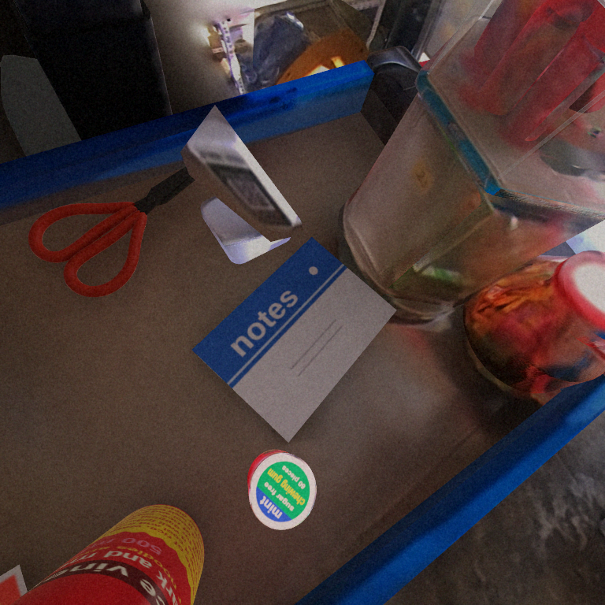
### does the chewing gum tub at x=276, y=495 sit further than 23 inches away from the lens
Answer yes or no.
No.

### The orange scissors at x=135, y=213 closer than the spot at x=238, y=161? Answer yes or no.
No.

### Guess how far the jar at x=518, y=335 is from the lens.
13.5 inches.

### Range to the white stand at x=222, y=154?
11.8 inches.

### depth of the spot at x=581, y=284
12.4 inches.

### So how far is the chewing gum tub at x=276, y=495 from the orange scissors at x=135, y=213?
12.7 inches.

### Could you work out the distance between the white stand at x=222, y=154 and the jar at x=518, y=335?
12.7 inches.

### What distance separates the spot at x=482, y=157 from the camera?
10.4 inches.

